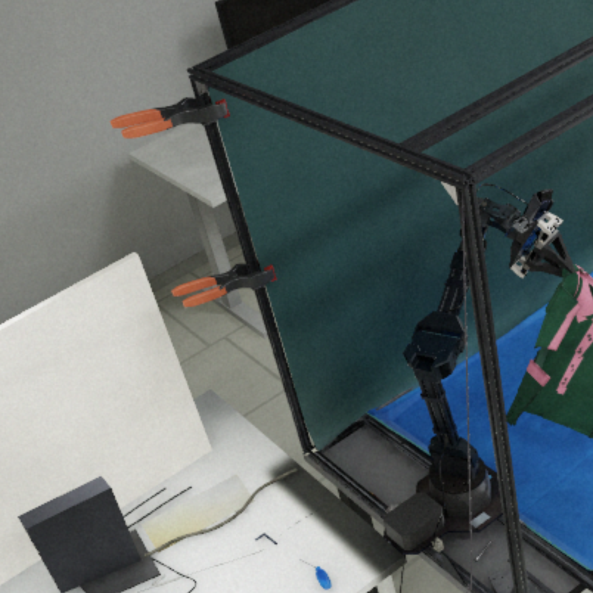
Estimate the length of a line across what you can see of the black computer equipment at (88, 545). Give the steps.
True size ~ 20.5 cm
Edges: (47, 568), (126, 525)
Size in pixels = sqrt((126 - 47)**2 + (568 - 525)**2) = 90 px
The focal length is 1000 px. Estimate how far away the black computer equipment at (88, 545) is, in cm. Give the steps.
Distance from the camera = focal length * true size / size in pixels = 1000 * 20.5 / 90 = 227.8 cm
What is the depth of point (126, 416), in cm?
242.6
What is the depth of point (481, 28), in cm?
224.1
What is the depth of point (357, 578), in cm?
218.2
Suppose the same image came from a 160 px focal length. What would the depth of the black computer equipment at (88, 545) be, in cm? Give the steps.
Distance from the camera = focal length * true size / size in pixels = 160 * 20.5 / 90 = 36.4 cm
